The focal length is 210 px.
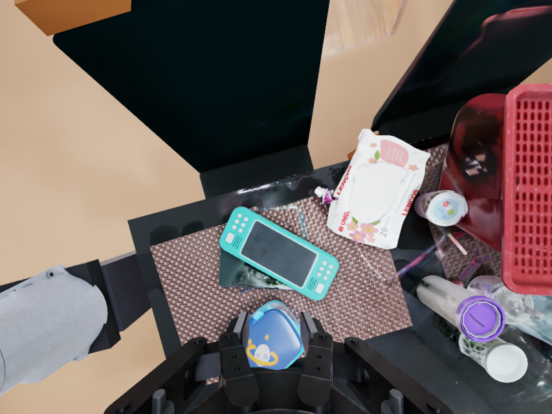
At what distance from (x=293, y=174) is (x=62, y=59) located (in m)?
1.557

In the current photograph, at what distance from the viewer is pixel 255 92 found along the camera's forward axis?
1.578 feet

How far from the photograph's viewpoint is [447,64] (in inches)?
21.08

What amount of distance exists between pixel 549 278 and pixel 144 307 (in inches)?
28.60

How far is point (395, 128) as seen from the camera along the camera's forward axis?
73.0 cm

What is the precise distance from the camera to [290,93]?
0.513 m

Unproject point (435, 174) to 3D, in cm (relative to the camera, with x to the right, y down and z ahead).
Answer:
(30.4, -6.2, 40.8)

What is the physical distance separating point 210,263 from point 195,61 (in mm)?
378

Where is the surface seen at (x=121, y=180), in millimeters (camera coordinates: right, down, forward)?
(-900, -154, 1193)

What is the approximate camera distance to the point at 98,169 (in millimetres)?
1192

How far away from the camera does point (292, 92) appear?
1.674 feet

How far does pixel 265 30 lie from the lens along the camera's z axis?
0.358 m

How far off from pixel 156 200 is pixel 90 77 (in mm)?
802

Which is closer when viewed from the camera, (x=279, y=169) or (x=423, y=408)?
(x=423, y=408)

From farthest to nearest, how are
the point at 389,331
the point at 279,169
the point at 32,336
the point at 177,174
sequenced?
the point at 177,174 > the point at 279,169 > the point at 389,331 > the point at 32,336

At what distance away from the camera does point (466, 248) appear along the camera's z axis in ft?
1.347

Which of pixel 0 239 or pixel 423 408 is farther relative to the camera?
pixel 0 239
